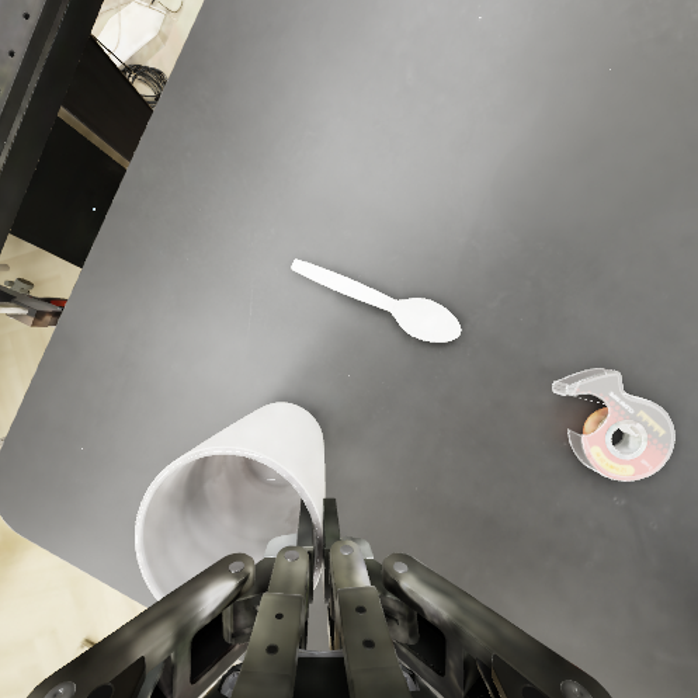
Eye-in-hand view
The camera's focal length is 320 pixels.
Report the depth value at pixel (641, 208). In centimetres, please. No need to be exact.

About 27 cm from the camera.

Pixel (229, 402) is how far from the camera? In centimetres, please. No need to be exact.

Looks like 27 cm.

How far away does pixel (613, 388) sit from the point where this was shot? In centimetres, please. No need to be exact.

That's 26 cm.

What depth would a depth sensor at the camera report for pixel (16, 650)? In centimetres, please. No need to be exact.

102 cm from the camera.

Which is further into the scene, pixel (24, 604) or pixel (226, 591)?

Pixel (24, 604), I'd say.

